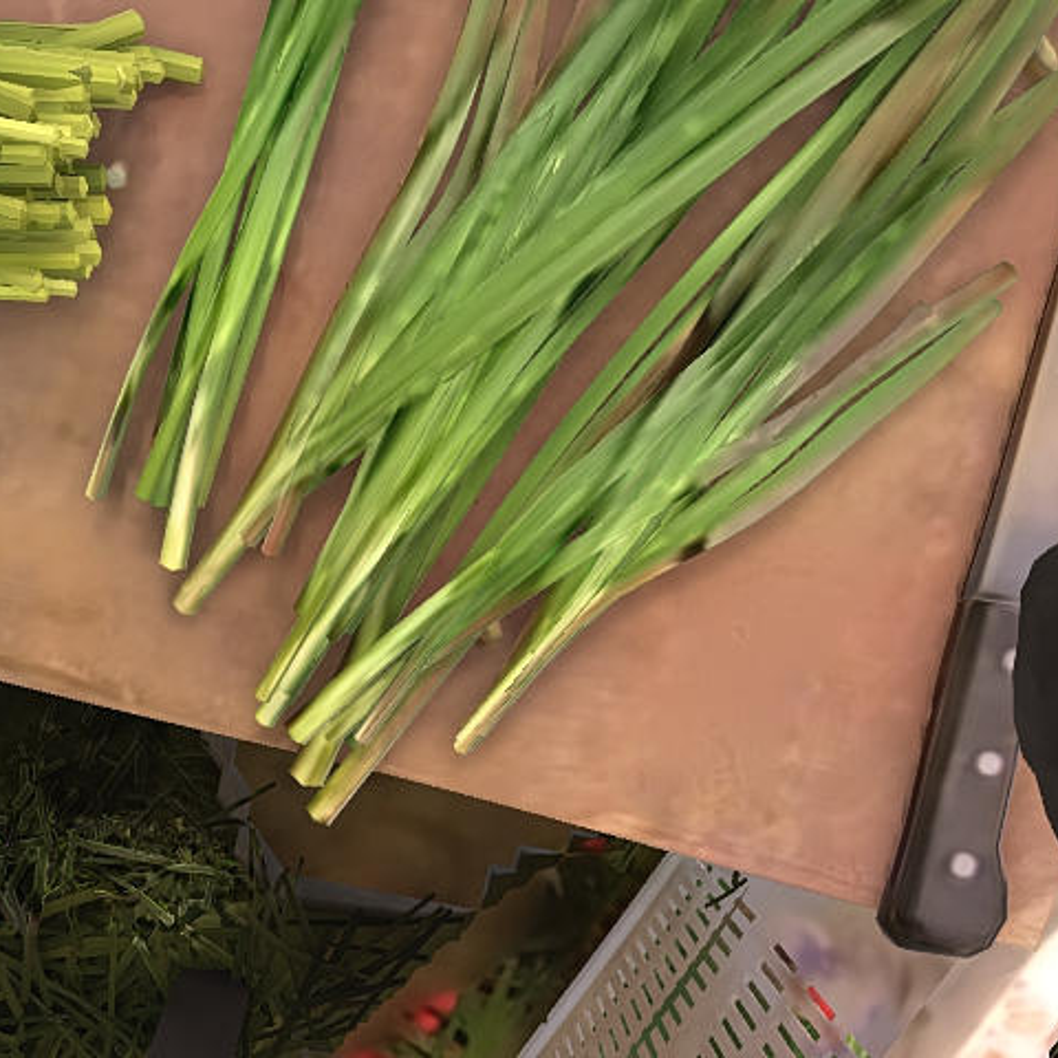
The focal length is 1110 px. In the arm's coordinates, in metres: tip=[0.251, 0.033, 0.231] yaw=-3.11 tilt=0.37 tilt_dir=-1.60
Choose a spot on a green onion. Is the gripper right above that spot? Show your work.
Green onion: at (408, 278)
Where the gripper would land: (378, 516)
Gap right in the image ~ 0.010 m
Gap up in the image ~ 0.070 m
Image right, in the arm's axes = (cos(yaw), sin(yaw)) = (cos(-3.11), sin(-3.11)) = (-1.000, -0.032)
Image up, in the arm's axes = (-sin(yaw), cos(yaw)) = (0.032, -1.000)
Move = gap right * image right + gap up * image up = 0.010 * (-1.000, -0.032) + 0.070 * (0.032, -1.000) = (-0.008, -0.070) m
Target = tip + move = (0.251, 0.033) + (-0.008, -0.070) = (0.243, -0.037) m
Distance to move = sqrt((-0.008)**2 + (-0.070)**2) = 0.070 m
Lined up (within 0.02 m)? 0.070 >= 0.02, so no
